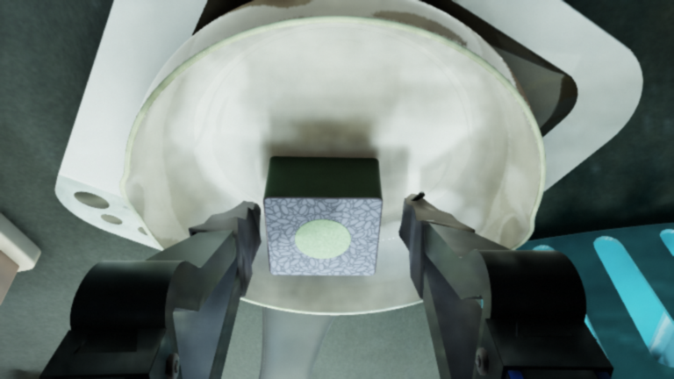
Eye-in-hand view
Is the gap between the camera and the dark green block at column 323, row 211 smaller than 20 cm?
yes
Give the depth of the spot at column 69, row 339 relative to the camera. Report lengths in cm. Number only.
10.2
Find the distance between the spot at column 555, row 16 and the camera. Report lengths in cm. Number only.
14.7
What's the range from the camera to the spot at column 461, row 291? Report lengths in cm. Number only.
12.3
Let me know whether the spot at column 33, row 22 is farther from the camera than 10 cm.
yes
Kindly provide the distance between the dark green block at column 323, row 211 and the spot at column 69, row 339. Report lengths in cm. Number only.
8.2
